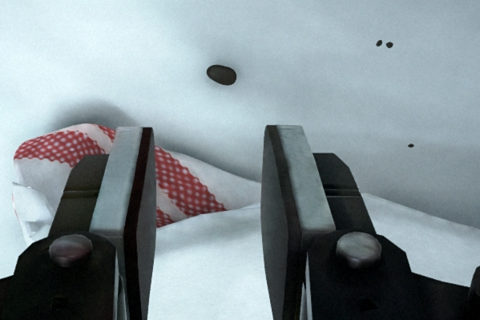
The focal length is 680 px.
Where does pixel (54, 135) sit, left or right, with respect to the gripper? Left
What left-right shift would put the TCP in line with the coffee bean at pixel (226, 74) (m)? 0.006 m to the right
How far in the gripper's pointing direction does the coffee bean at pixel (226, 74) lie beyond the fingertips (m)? 0.063 m
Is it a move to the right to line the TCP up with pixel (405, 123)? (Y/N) Y
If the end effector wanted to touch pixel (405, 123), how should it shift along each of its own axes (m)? 0.058 m to the right, then 0.020 m down, then 0.066 m forward
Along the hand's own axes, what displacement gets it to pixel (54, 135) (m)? 0.040 m to the left, then 0.015 m down, then 0.048 m forward
